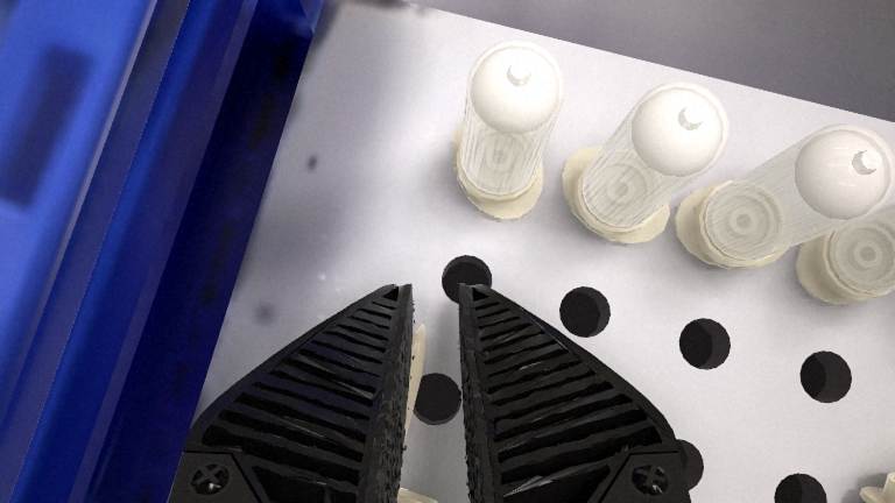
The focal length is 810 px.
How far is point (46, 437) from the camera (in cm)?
13.5
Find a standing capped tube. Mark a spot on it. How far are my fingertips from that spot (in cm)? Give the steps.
Where the fingertips would meet: pixel (436, 299), depth ~ 15.4 cm
Standing capped tube: pixel (816, 169), depth ~ 11.3 cm
Forward = object depth - fingertip depth = 11.3 - 15.4 = -4.1 cm
Right of the fingertips ~ 5.4 cm
Down from the fingertips ~ -2.1 cm
Straight-line distance = sqrt(forward**2 + right**2 + down**2) = sqrt((-4.1)**2 + 5.4**2 + (-2.1)**2) = 7.1 cm
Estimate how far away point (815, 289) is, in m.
0.160
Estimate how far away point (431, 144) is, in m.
0.166
